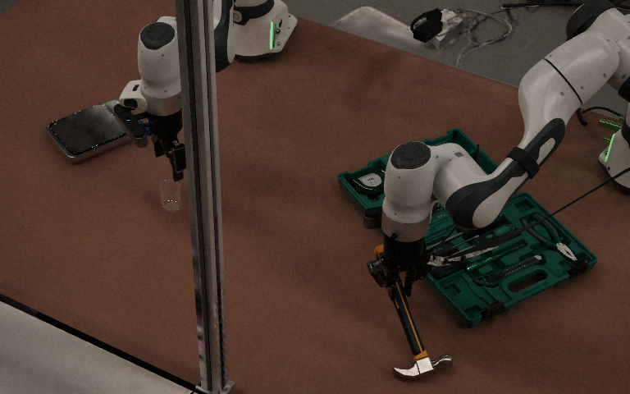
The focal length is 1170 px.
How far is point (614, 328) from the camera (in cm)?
237.6
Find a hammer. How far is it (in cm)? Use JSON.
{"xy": [420, 363], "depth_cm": 226.7}
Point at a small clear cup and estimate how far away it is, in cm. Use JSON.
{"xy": [171, 203], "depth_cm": 259.1}
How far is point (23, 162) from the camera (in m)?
2.737
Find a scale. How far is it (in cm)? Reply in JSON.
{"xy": [75, 139], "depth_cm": 275.6}
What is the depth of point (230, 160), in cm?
274.7
